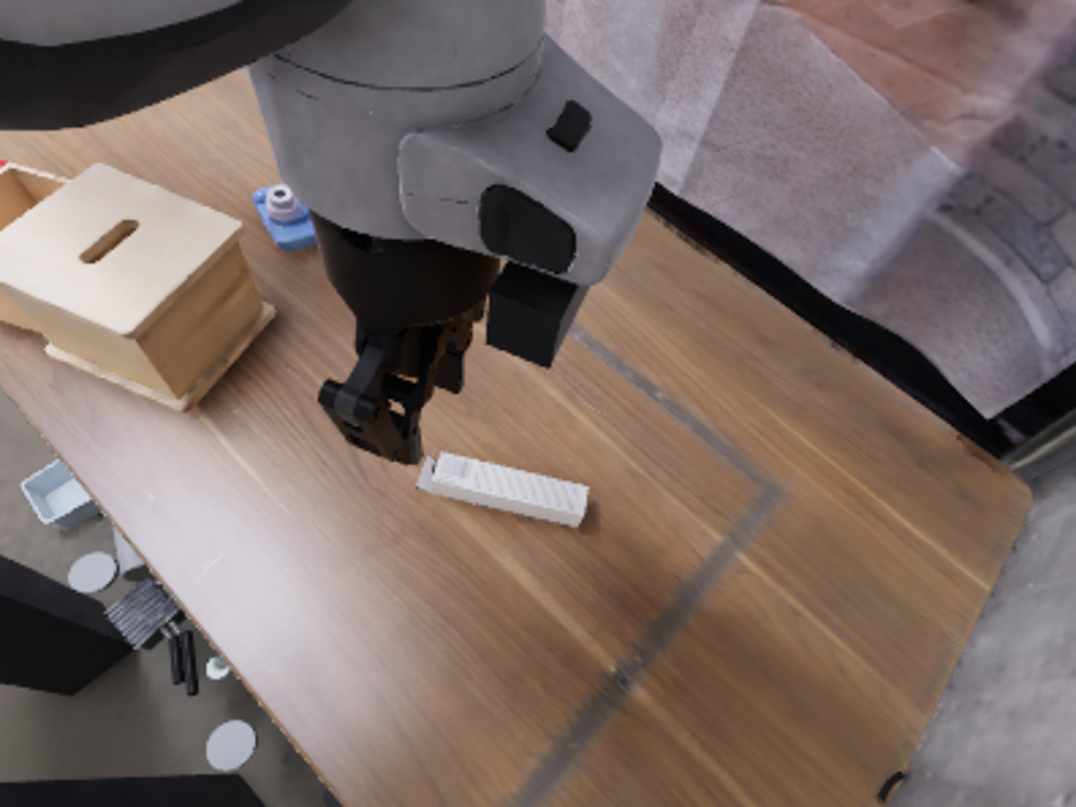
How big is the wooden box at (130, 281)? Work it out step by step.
Physical span ≈ 21.0 cm
Endpoints: (52, 358), (208, 206)
Span in the image = sqrt((208 - 52)^2 + (358 - 206)^2) = 218 px
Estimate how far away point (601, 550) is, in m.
0.525
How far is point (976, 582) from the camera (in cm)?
57.1
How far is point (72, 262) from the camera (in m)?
0.446
